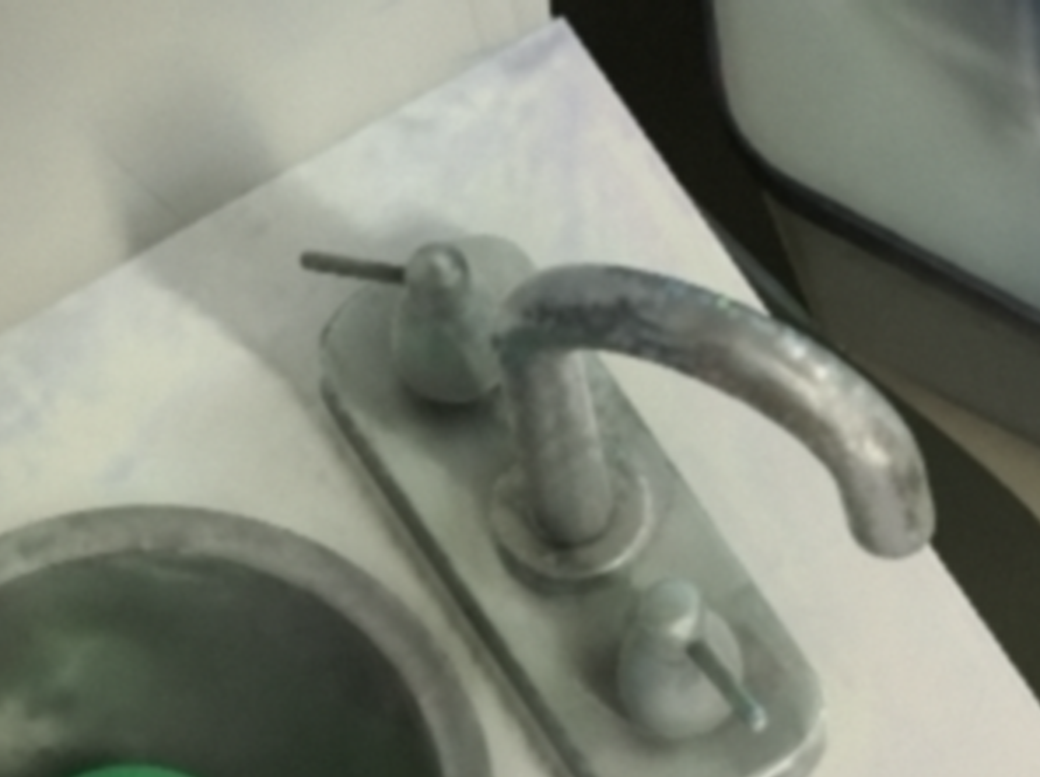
Prompt: Judging by the image, how wide do you think the tap knob seen at [660, 666] is, in m? Just the number.
Response: 0.03

Prompt: What depth does the camera see the tap spout seen at [877, 491] at, in m? Just the number.
Response: 1.65

